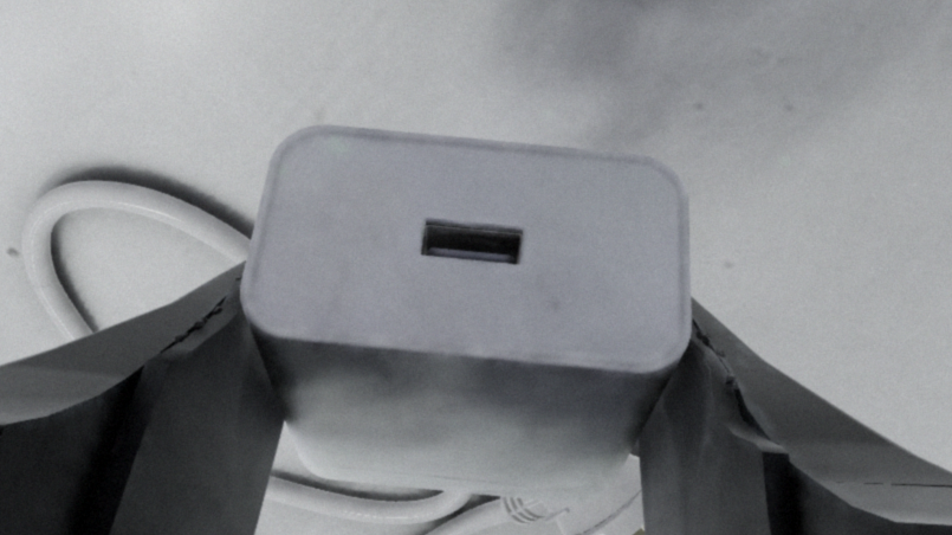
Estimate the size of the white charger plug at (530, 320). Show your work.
Actual size ≈ 5.4 cm
Endpoints: (240, 293), (690, 336)
Size in the image = √((690 - 240)² + (336 - 293)²) = 452 px
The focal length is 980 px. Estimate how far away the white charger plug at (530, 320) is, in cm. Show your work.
Distance from the camera = focal length × actual size / size in the image = 980 × 5.4 / 452 = 11.7 cm
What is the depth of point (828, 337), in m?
0.239
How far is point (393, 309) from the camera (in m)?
0.118
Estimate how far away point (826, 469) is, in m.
0.083
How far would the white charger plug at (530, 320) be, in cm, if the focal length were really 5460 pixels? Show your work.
Distance from the camera = focal length × actual size / size in the image = 5460 × 5.4 / 452 = 65.2 cm
